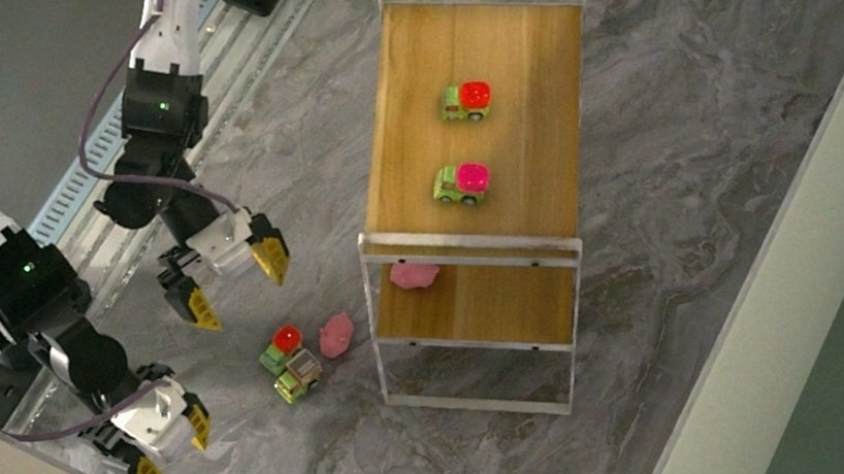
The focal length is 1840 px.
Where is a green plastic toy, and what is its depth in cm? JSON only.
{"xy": [289, 349], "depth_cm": 201.7}
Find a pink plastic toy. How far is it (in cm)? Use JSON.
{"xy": [329, 338], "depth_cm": 202.4}
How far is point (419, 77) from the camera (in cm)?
180.8
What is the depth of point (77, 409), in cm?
204.2
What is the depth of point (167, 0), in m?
1.871
